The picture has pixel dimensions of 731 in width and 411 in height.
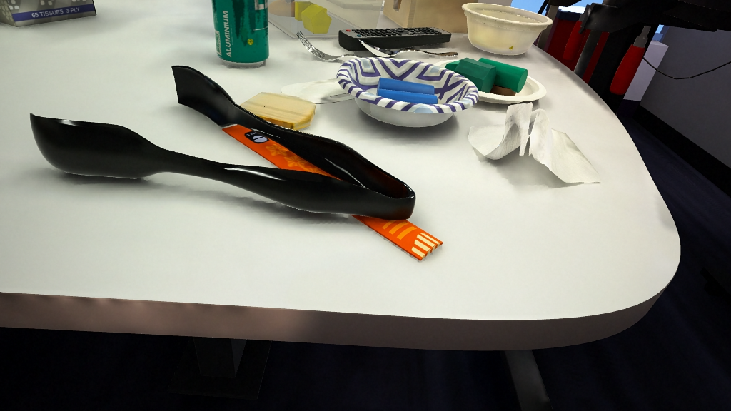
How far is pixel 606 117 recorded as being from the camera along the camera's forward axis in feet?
1.714

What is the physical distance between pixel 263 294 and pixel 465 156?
0.240 m

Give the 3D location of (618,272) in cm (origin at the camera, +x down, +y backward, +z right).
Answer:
(4.5, -27.7, 16.9)

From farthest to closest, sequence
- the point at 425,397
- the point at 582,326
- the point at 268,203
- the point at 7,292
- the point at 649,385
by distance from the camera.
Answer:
the point at 649,385
the point at 425,397
the point at 268,203
the point at 582,326
the point at 7,292

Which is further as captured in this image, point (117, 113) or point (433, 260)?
point (117, 113)

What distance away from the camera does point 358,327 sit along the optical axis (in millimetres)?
230

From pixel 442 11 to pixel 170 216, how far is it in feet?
2.296

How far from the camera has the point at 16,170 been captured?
0.963 feet

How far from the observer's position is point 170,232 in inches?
10.21

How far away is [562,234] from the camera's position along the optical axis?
0.305 m

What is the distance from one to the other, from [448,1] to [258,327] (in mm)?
749

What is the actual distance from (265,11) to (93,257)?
375 mm

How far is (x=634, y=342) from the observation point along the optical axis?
1.204 m

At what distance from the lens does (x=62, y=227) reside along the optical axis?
0.252 m

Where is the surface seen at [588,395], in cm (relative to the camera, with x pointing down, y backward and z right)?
(47.9, -104.5, 56.2)

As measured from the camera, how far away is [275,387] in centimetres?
97.1

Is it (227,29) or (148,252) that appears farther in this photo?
(227,29)

